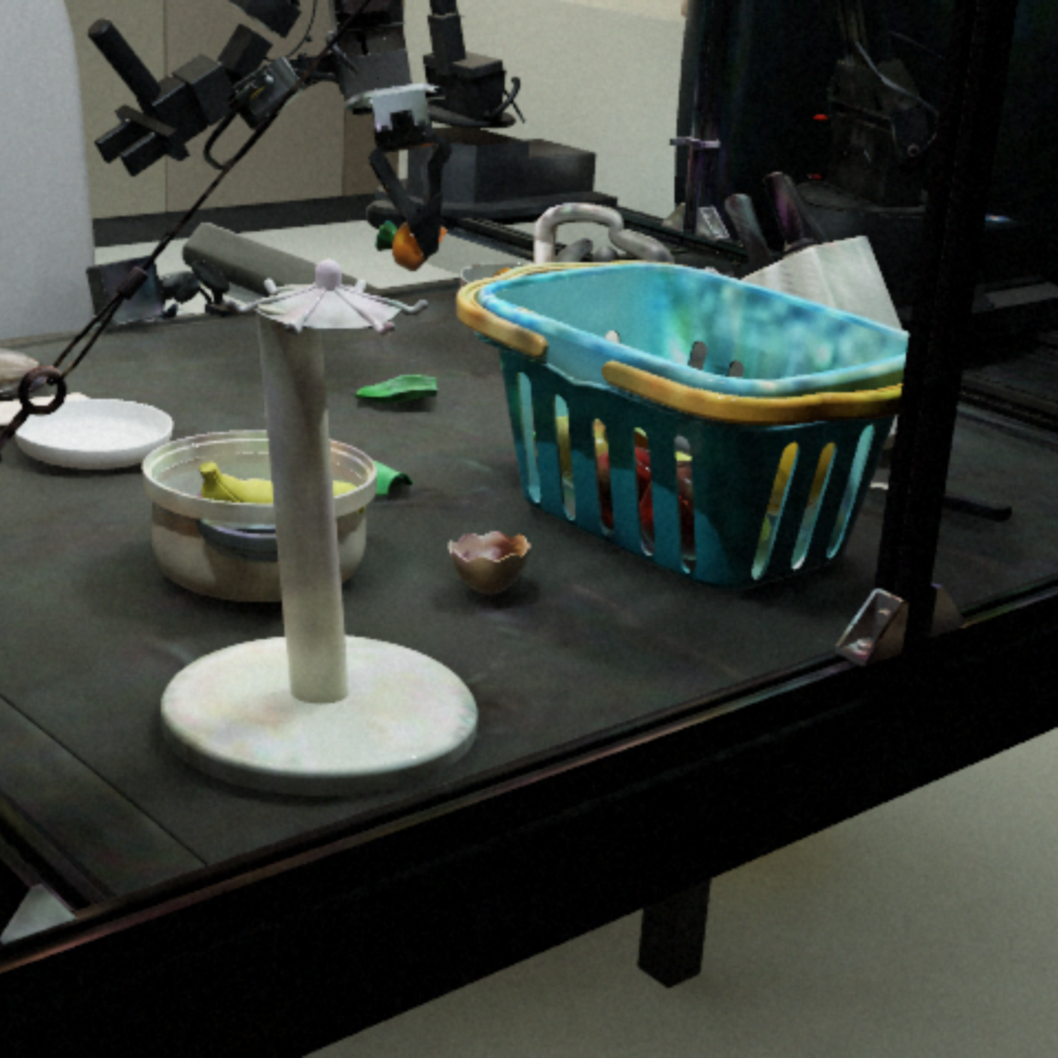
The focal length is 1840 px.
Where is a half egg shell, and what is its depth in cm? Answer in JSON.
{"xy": [483, 558], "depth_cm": 95.3}
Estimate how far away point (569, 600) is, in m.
0.981
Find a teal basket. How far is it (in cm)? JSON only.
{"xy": [532, 316], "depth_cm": 101.6}
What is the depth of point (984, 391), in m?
1.364
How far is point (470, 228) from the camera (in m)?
1.785
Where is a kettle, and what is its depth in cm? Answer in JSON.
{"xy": [640, 243], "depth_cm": 131.7}
